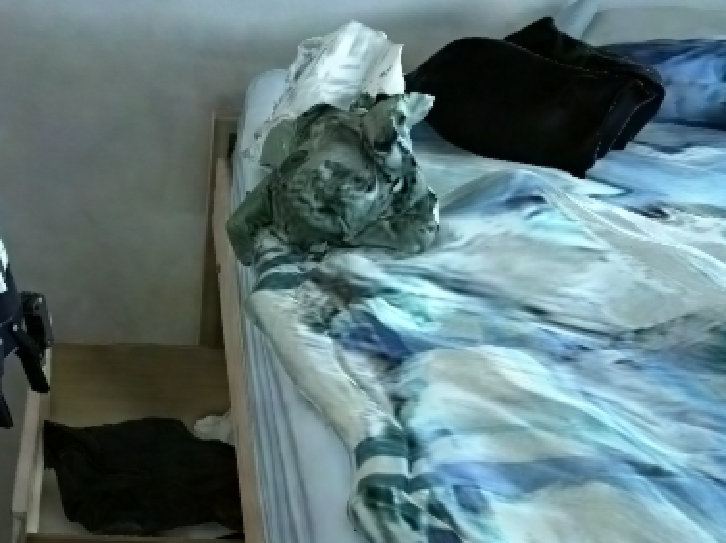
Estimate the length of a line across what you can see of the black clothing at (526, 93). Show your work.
Physical size ≈ 26.5 cm
Edge pixels: (439, 50), (627, 143)
Size in the image = sqrt((627 - 439)^2 + (143 - 50)^2) = 210 px
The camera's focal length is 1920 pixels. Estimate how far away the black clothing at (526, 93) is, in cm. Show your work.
Distance from the camera = focal length * physical size / size in the image = 1920 * 26.5 / 210 = 242.3 cm
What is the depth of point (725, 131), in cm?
256.4
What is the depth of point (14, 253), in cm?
302.8
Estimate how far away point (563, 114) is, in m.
2.36
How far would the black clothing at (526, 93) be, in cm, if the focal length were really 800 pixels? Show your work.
Distance from the camera = focal length * physical size / size in the image = 800 * 26.5 / 210 = 101.0 cm
